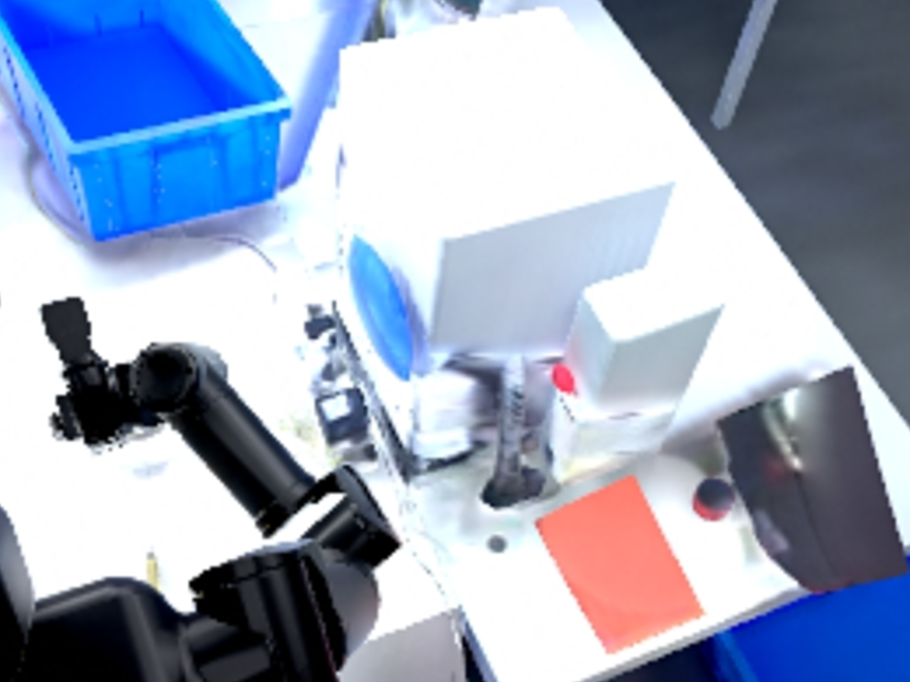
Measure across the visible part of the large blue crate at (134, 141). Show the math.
Actual size ≈ 33.8 cm
Edges: (28, 123), (223, 9)
Size in the image = √((223 - 28)² + (123 - 9)²) = 226 px
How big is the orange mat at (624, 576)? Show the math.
Actual size ≈ 19.8 cm
Edges: (584, 496), (654, 635)
Size in the image = √((654 - 584)² + (635 - 496)²) = 156 px
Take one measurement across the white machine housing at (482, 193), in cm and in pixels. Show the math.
Actual size ≈ 58.3 cm
Edges: (419, 35), (595, 475)
Size in the image = √((595 - 419)² + (475 - 35)²) = 474 px
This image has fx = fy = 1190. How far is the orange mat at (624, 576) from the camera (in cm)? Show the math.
Depth = focal length · actual size / size in the image = 1190 · 19.8 / 156 = 151.0 cm
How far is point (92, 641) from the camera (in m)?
0.834
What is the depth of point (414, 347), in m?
1.343
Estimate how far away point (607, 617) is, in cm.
144.7
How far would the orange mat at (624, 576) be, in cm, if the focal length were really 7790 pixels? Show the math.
Depth = focal length · actual size / size in the image = 7790 · 19.8 / 156 = 988.7 cm
